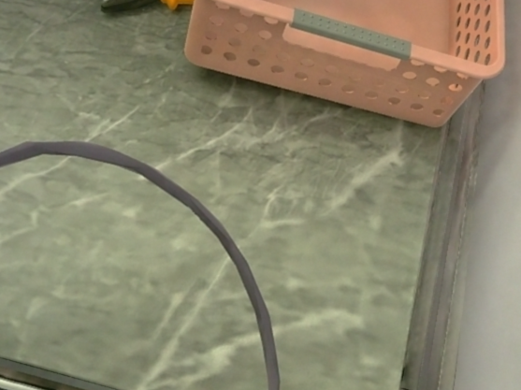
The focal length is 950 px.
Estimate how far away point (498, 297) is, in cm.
58.7
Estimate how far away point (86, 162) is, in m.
0.61
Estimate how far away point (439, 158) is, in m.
0.71
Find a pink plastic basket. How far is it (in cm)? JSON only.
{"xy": [363, 13], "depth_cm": 71.5}
